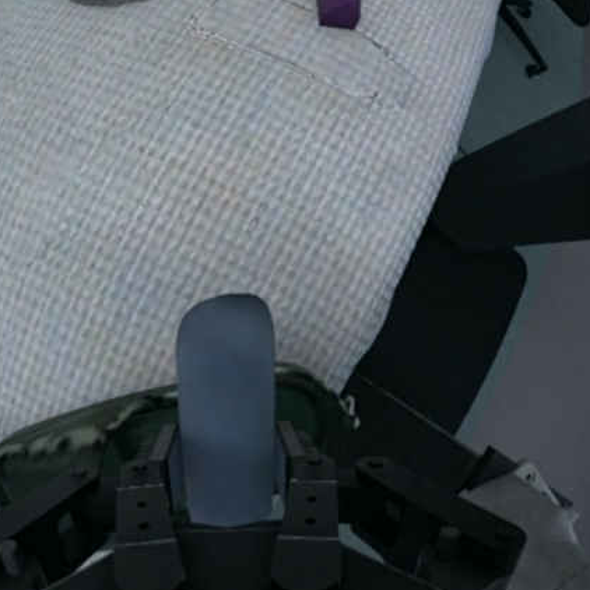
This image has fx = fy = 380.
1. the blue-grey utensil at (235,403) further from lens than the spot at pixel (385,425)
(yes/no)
No
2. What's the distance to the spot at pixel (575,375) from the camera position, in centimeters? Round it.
Depth: 125 cm.
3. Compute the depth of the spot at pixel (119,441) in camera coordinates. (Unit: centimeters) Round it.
Around 22 cm.
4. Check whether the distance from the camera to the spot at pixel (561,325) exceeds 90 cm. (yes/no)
Yes
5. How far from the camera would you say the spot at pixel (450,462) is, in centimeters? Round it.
It's roughly 33 cm from the lens.
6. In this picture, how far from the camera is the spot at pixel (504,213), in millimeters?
Estimated at 570 mm.
